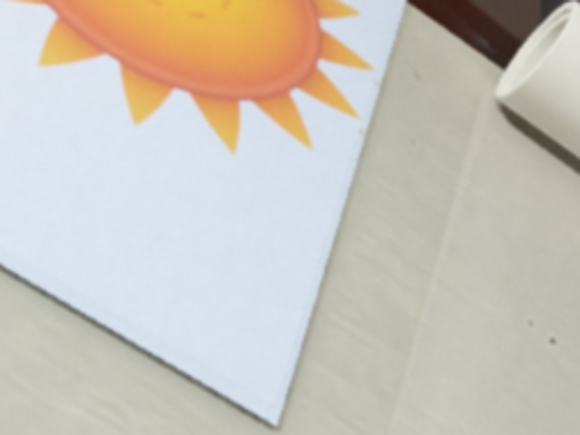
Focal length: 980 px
Operator: Straight-line distance, the surface at (17, 5) to the surface at (431, 118)? A rough figure will do. Reply in plain English.
Robot: Just about 21 centimeters.
Operator: Which is closer to where the photo was taken from, the surface at (562, 84) or the surface at (17, 5)? Reply in plain English.
Robot: The surface at (17, 5), I think.
Operator: how far away is the surface at (3, 44) from the camera in this shot
A rough figure will do. Reply in plain English.
Robot: Roughly 35 centimeters from the viewpoint.
Operator: depth of the surface at (40, 146)
A rough figure will do. Reply in plain English.
Robot: I'd say 33 centimeters.
